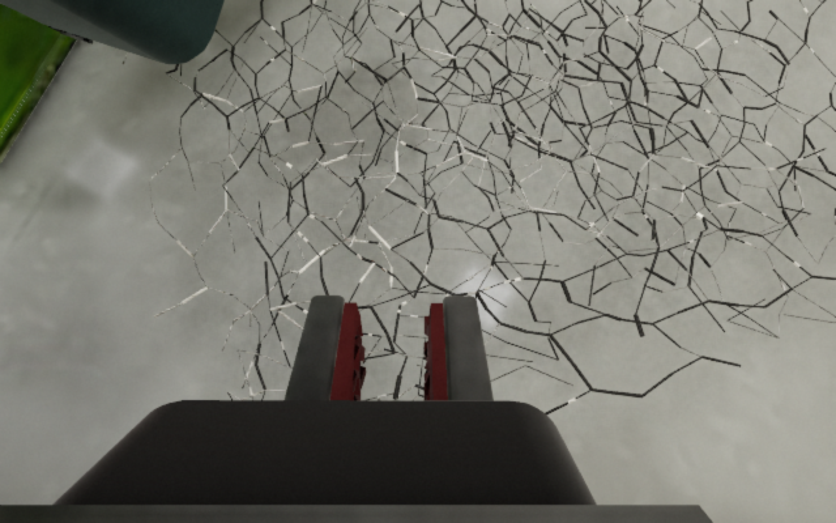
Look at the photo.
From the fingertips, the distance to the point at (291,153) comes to 8 cm.
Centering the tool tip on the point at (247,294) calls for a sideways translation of 4 cm left.
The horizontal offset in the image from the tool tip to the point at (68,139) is 9 cm left.
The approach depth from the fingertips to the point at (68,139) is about 8 cm.
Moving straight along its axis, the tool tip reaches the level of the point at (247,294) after 4 cm.
